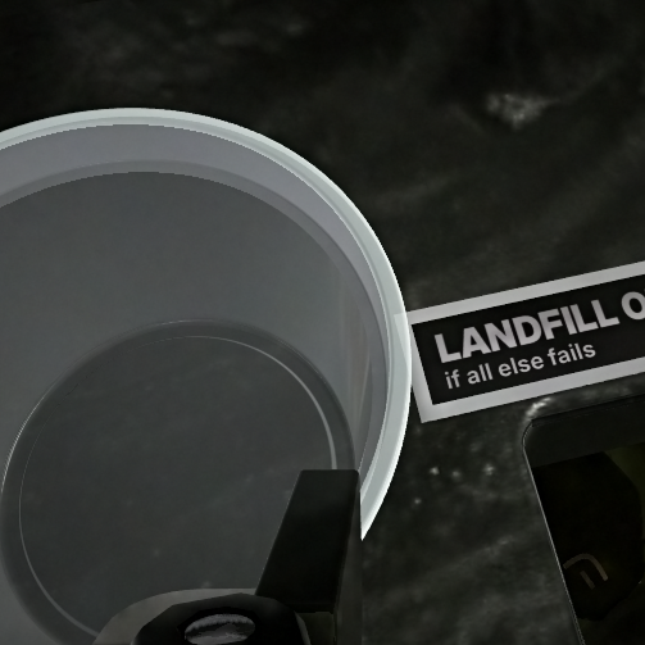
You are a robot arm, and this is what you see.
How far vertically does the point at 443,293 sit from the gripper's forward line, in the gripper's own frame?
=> Up 0.017 m
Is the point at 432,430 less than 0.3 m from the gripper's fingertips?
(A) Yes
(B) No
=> (A)
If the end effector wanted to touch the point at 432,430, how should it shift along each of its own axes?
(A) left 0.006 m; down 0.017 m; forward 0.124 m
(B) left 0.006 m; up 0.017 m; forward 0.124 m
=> (A)
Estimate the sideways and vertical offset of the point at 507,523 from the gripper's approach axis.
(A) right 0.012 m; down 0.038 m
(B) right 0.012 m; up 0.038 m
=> (A)
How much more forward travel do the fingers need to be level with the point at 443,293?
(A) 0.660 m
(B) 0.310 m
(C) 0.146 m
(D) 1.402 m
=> (C)
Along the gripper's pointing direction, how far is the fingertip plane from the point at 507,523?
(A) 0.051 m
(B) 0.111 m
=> (B)
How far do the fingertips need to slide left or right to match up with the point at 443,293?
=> Left 0.003 m
